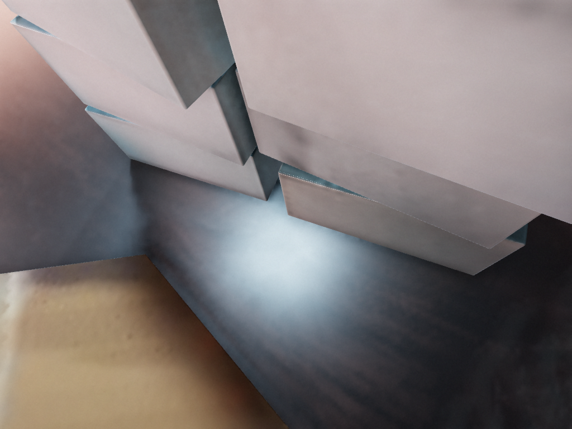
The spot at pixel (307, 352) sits 21.0 cm from the camera.
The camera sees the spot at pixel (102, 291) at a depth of 23.9 cm.
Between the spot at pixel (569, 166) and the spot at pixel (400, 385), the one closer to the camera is the spot at pixel (569, 166).
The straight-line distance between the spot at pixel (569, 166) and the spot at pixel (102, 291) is 27.0 cm.
